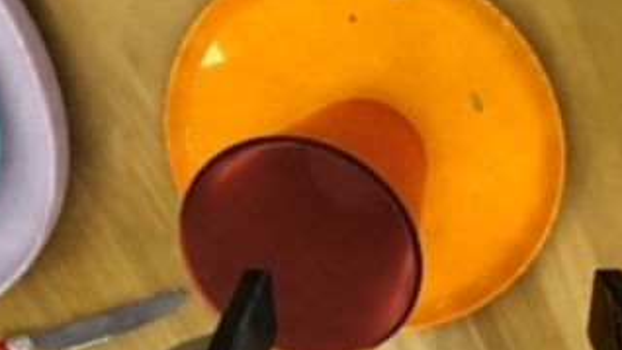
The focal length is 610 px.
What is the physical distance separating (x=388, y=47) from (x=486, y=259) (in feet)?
0.34

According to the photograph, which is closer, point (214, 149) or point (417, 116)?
point (417, 116)

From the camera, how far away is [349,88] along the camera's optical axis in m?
0.26

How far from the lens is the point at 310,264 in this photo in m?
0.25

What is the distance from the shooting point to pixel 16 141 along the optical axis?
1.102 ft

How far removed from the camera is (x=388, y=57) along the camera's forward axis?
0.25 m

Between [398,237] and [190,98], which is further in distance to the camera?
[190,98]

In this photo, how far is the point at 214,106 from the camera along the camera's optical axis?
287 mm

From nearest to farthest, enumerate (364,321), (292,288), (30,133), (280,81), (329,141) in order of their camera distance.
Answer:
(329,141) < (364,321) < (292,288) < (280,81) < (30,133)

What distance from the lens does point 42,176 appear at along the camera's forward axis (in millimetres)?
340

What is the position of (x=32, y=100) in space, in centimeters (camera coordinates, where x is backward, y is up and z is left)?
(-32.2, 3.7, 13.1)

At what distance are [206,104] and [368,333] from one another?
0.439 feet

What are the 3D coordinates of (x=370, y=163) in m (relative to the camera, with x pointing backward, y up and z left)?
(-0.190, 0.004, -0.019)

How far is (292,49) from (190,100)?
56 mm

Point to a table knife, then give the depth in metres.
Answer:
(137, 315), 0.360 metres

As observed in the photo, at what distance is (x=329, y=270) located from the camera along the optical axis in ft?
0.81

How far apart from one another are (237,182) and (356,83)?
0.07m

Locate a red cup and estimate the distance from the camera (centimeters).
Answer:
(319, 249), 25.8 centimeters

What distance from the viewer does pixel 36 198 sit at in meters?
0.35
